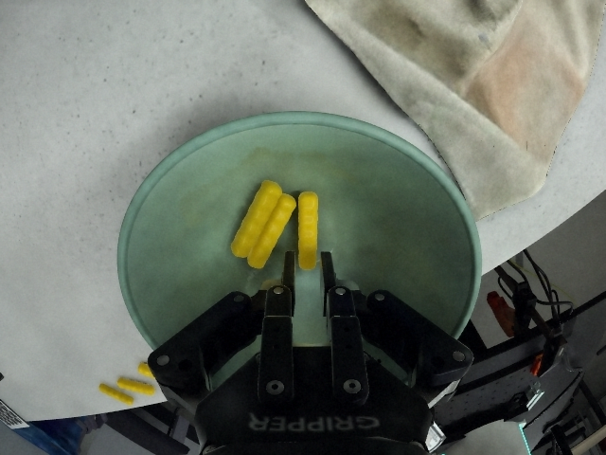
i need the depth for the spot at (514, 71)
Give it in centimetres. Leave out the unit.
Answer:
14
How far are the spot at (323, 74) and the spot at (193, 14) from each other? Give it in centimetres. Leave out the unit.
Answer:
9
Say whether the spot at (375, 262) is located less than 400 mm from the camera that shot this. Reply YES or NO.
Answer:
YES
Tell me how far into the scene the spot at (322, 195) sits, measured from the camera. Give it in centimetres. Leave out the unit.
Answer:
18
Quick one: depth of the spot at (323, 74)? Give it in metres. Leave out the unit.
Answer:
0.16
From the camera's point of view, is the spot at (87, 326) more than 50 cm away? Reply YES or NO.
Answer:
NO
